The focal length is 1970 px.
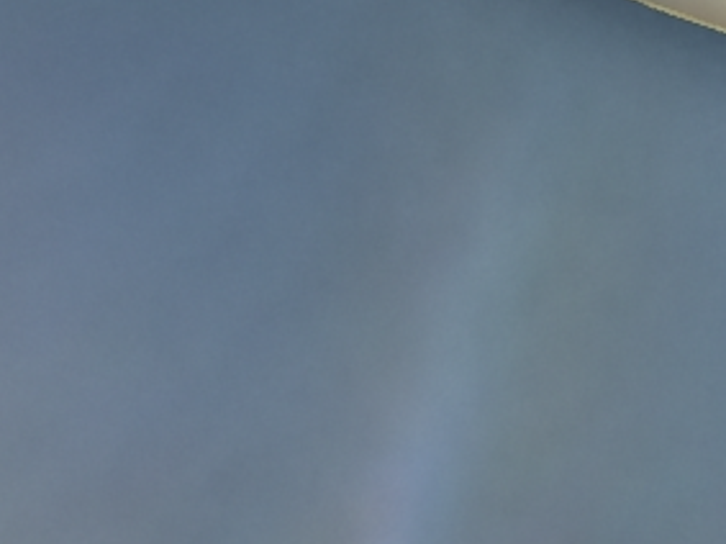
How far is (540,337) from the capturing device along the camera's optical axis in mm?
196

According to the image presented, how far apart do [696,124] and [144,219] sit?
0.056m

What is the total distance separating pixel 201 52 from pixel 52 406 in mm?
38

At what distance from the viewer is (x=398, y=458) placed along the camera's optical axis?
0.196 metres

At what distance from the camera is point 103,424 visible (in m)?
0.197

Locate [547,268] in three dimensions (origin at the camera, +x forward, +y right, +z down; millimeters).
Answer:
(196, 18, 0)

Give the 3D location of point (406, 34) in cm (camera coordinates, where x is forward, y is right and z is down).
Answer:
(19.8, 0.4, -2.4)

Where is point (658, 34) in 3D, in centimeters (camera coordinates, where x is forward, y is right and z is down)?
(19.7, 3.0, -2.4)

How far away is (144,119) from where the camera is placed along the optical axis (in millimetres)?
199

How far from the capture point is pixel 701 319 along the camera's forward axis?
0.641 ft

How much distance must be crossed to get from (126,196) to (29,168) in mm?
10

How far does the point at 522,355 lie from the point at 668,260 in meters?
0.017

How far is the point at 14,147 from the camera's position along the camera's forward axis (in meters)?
0.199

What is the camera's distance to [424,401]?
0.642 ft

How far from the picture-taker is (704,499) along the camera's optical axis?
0.194 metres

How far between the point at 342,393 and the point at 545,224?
0.026 meters

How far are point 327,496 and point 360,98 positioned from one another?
0.040 m

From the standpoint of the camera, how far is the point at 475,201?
0.197 metres
